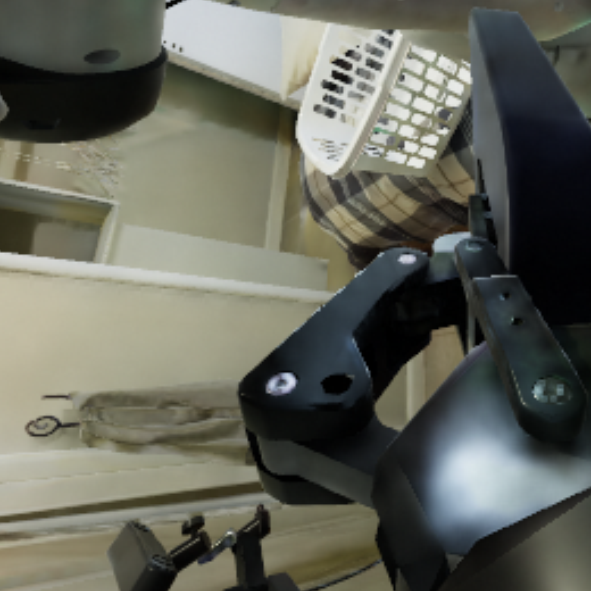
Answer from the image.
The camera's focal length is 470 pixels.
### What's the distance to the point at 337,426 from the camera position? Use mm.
88

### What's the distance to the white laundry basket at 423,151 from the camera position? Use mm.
1129

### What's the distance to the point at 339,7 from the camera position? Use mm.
309

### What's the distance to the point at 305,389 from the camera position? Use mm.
91

